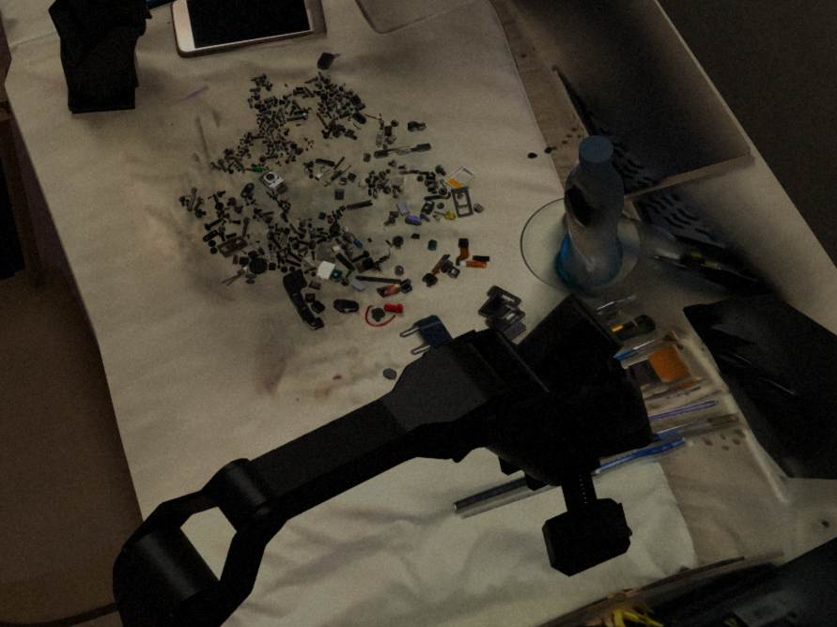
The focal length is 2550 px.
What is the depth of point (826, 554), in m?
2.192
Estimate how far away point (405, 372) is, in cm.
183.3
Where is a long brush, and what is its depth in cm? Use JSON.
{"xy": [690, 429], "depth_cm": 226.4}
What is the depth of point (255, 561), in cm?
177.1
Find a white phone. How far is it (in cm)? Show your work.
Pixel: (201, 14)
Edges: (173, 30), (323, 7)
Size in pixels = √((323 - 173)² + (30 - 7)²) = 152 px
Actual size ≈ 15.0 cm
Depth = focal length × actual size / size in pixels = 2550 × 15.0 / 152 = 251.6 cm
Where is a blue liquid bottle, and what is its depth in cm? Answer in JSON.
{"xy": [602, 253], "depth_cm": 232.0}
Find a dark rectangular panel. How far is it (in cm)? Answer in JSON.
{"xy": [629, 71], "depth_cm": 248.2}
